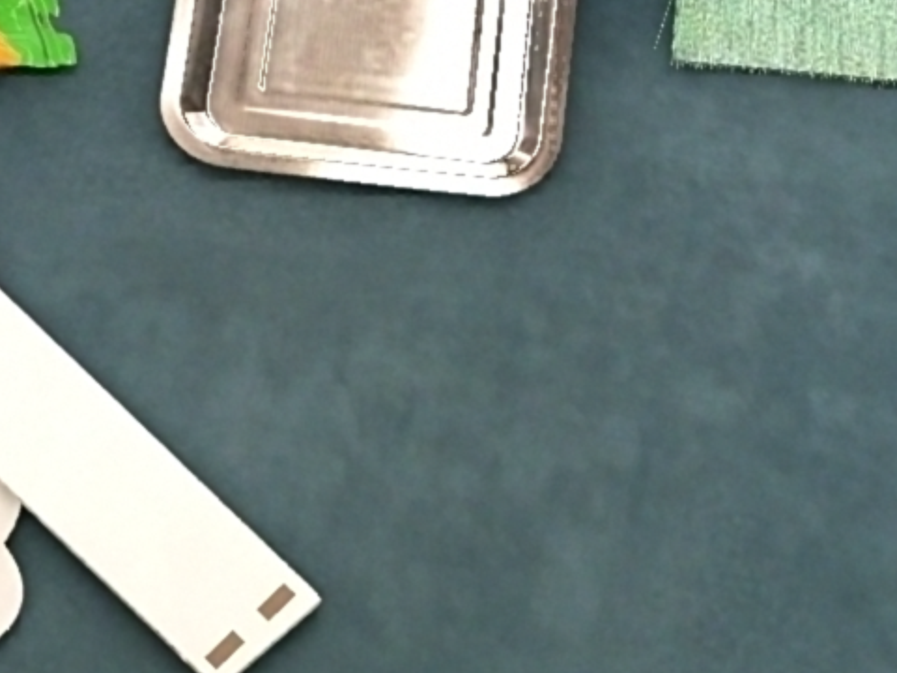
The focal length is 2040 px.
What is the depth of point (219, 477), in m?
0.87
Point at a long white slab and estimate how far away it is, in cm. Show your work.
Pixel: (94, 447)
Endpoints: (4, 485), (100, 387)
Span in the image = sqrt((100 - 4)^2 + (485 - 387)^2) = 137 px
True span: about 5.7 cm
Distance = focal length * true span / span in the image = 2040 * 5.7 / 137 = 84.9 cm
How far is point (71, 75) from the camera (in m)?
0.94
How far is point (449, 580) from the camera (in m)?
0.85
